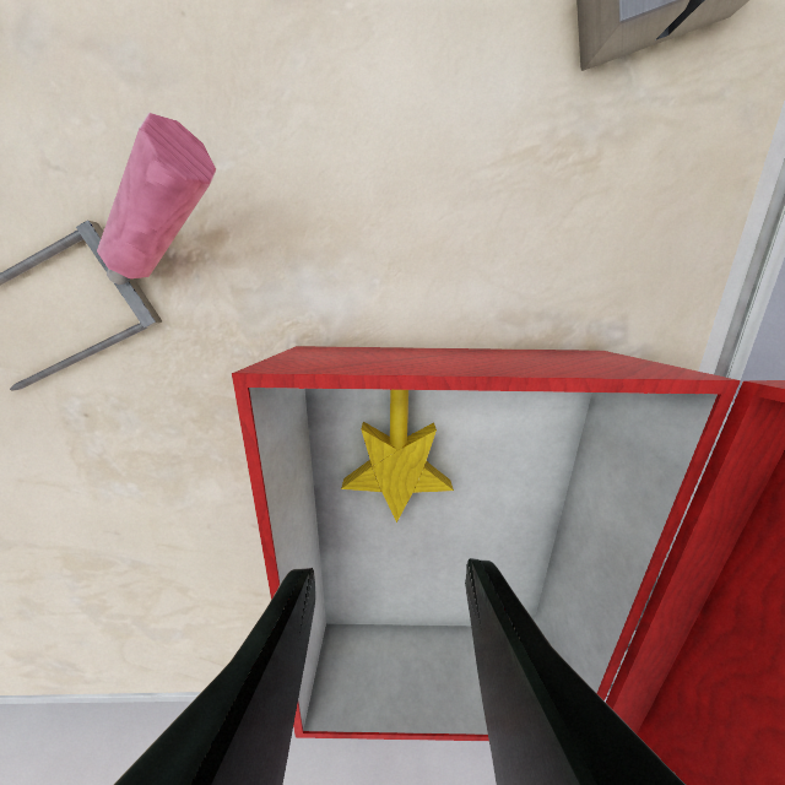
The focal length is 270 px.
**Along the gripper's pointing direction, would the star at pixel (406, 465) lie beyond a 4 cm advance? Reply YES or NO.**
YES.

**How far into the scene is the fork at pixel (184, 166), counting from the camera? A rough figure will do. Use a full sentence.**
The fork at pixel (184, 166) sits 8 cm from the camera.

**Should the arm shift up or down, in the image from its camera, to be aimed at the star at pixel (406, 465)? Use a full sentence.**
To be aimed dead at the star at pixel (406, 465), I should move in my camera view up.

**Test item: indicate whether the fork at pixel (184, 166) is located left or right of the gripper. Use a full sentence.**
The side of the gripper that the fork at pixel (184, 166) is on is the left.

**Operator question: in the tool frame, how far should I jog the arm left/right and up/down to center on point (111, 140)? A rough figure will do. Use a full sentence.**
Aligning the claw with point (111, 140) in the gripper frame takes 13 cm left and 18 cm up.

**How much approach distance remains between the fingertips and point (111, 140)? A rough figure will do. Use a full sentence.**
Moving straight along its axis, the tool tip reaches the level of point (111, 140) after 5 cm.

